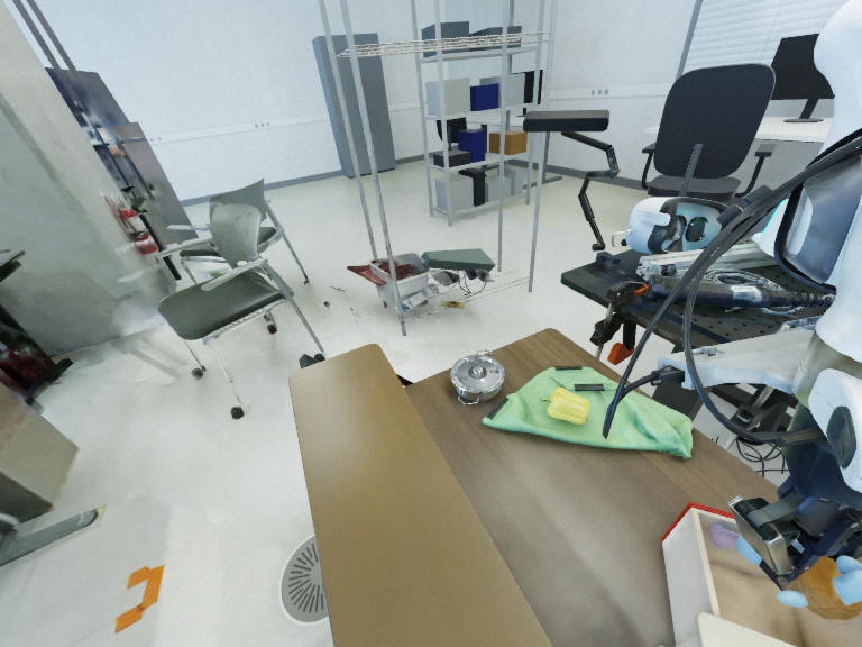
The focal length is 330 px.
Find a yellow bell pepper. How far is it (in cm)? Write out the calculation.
Position in the image: (562, 408)
Opposite edges: (550, 398), (586, 416)
Apparent size = sqrt((586 - 550)^2 + (416 - 398)^2) = 40 px
True size: about 6.2 cm
Depth = focal length * true size / apparent size = 330 * 6.2 / 40 = 51.1 cm
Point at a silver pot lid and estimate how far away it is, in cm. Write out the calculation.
Position in the image: (483, 380)
Opposite edges: (451, 374), (504, 374)
Apparent size = 504 - 451 = 53 px
True size: about 9.8 cm
Depth = focal length * true size / apparent size = 330 * 9.8 / 53 = 61.0 cm
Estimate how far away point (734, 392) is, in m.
1.353
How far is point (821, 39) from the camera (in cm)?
52.3
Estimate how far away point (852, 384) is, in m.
0.181
